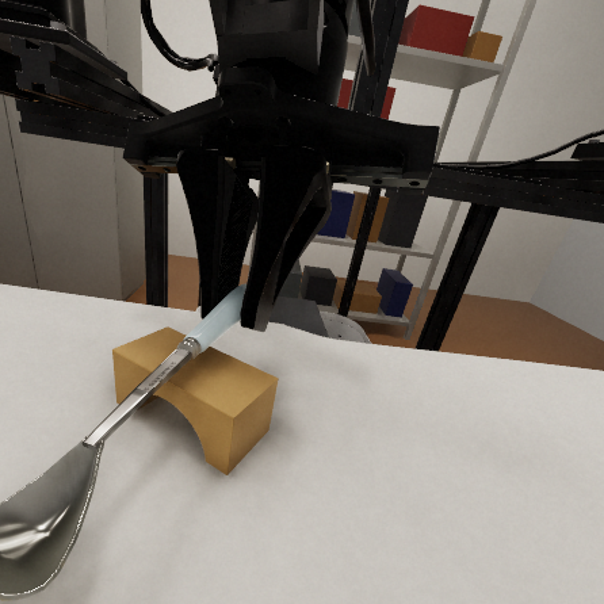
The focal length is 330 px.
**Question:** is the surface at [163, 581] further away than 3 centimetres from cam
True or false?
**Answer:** true

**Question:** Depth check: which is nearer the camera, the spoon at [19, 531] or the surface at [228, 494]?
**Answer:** the spoon at [19, 531]

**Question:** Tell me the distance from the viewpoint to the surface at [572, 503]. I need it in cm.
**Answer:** 13.0 centimetres

